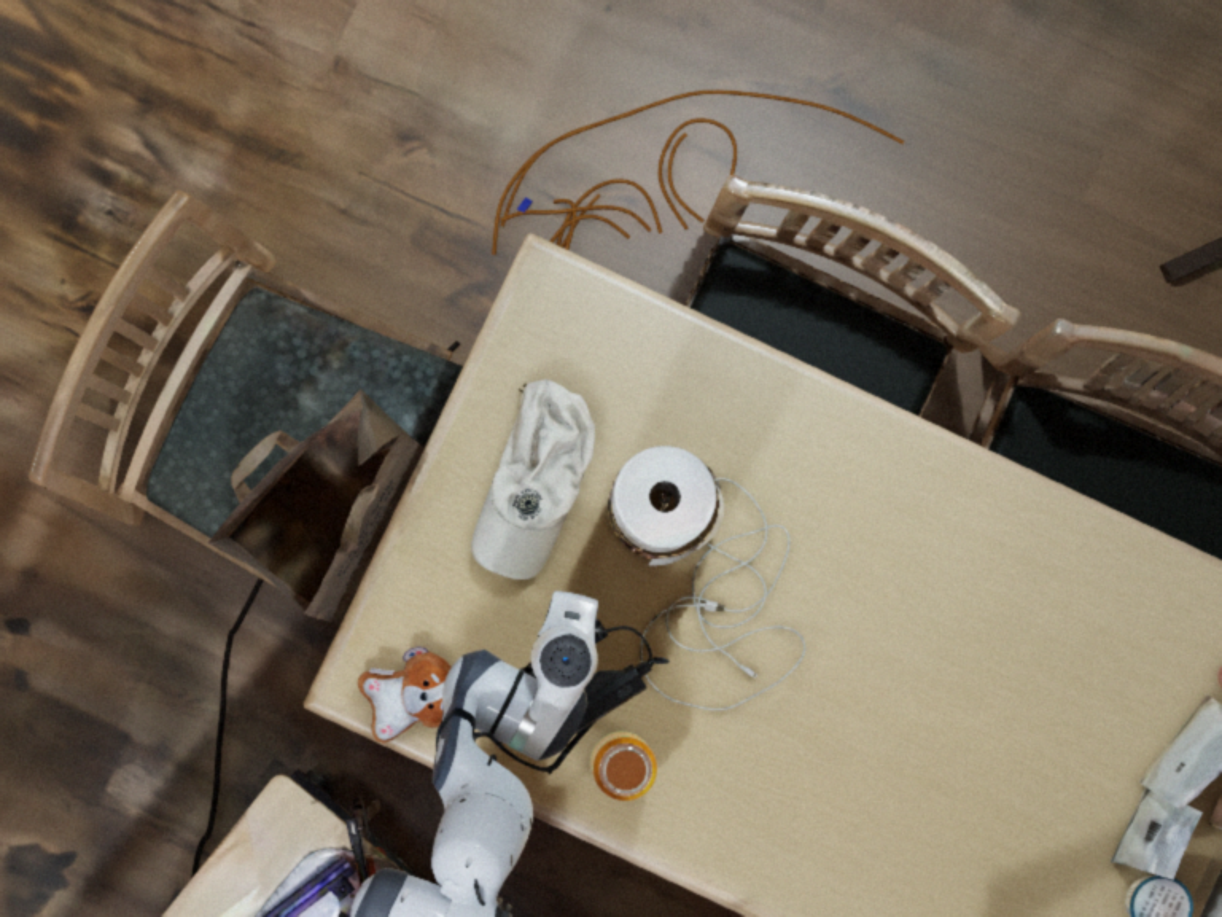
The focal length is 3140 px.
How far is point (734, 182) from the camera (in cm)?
446.1
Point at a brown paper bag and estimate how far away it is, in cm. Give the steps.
Position in the image: (311, 537)
Edges: (270, 579), (364, 391)
Size in pixels = √((364 − 270)² + (579 − 391)²) = 210 px
Actual size ≈ 31.7 cm
Distance from the camera = focal length × actual size ÷ size in pixels = 3140 × 31.7 ÷ 210 = 474.0 cm
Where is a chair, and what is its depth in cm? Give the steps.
Position in the image: (284, 344)
Edges: (170, 525), (311, 291)
Size in pixels = √((311 − 170)² + (525 − 291)²) = 273 px
Actual size ≈ 42.4 cm
Distance from the camera = focal length × actual size ÷ size in pixels = 3140 × 42.4 ÷ 273 = 487.7 cm
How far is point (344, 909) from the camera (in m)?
4.535
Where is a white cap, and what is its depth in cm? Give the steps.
Position in the image: (524, 521)
Edges: (507, 576), (566, 390)
Size in pixels = √((566 − 507)² + (576 − 390)²) = 195 px
Actual size ≈ 27.9 cm
Distance from the camera = focal length × actual size ÷ size in pixels = 3140 × 27.9 ÷ 195 = 449.3 cm
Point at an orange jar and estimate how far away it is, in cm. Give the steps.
Position in the image: (616, 777)
Edges: (595, 780), (652, 751)
Size in pixels = √((652 − 595)² + (780 − 751)²) = 64 px
Actual size ≈ 8.9 cm
Distance from the camera = focal length × actual size ÷ size in pixels = 3140 × 8.9 ÷ 64 = 436.7 cm
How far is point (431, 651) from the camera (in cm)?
452.4
